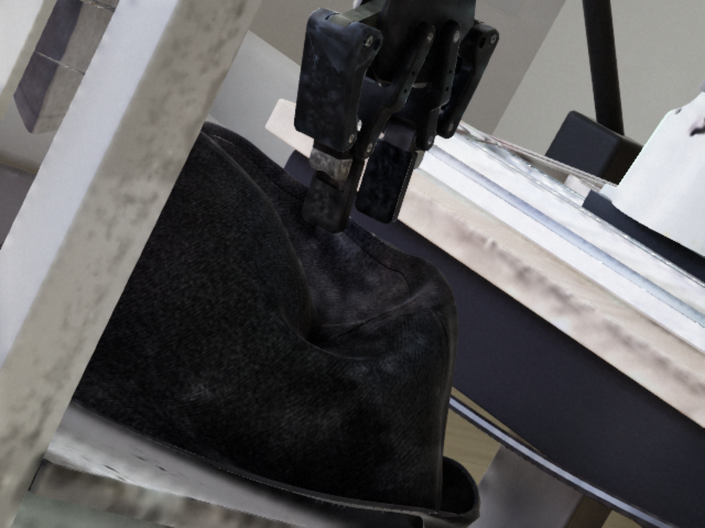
### Tell me: pixel (537, 228) or pixel (459, 519), which is nearer the camera?
Pixel (459, 519).

### How far from the camera would you say pixel (36, 88) is?
665 mm.

### Does pixel (551, 244) lie beyond 2700 mm of the camera? True or false?
False.

### Could you tell me how far apart pixel (465, 514) and pixel (551, 244) really are?
540 mm.

### Is distance camera to pixel (393, 53) smaller than 1100 mm? True or false?
True.

### depth of pixel (465, 514)
702 mm.

### Estimate the real-world distance between pixel (36, 88) and pixel (459, 519).
246 mm.

### what is distance of pixel (424, 450) to the camera
698 mm.

